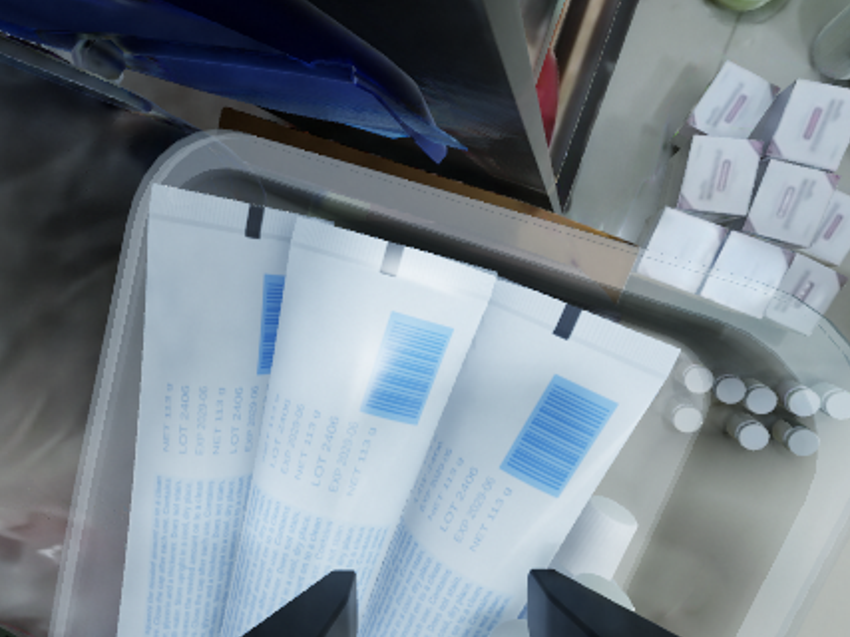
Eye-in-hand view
how far to the spot at pixel (48, 311) from gripper tips in each direction
Answer in centimetres.
11.9 centimeters to the left, then 4.4 centimeters up, then 9.5 centimeters forward
Estimate depth: the spot at pixel (620, 530). Answer in centimetres.
around 16.7 centimeters
From the fingertips, how far forward (along the gripper axis) is the spot at pixel (277, 325), in centimetres?
around 7.7 centimeters
Q: lateral offset of the spot at pixel (277, 325) from the end effector's fingertips. Answer in centimetres.
4.3 centimeters to the left
